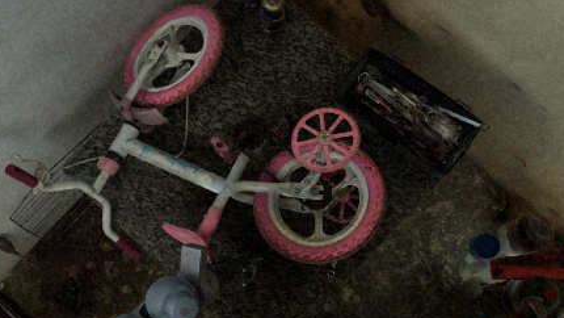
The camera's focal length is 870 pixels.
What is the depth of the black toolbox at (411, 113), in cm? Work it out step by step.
True size ≈ 31.9 cm
Edges: (349, 69), (466, 152)
Apparent size = √((466 − 349)² + (152 − 69)²) = 143 px
Distance from the camera = focal length × true size ÷ apparent size = 870 × 31.9 ÷ 143 = 194.1 cm
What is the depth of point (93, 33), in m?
1.929
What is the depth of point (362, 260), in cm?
202.0
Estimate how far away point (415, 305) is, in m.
2.721
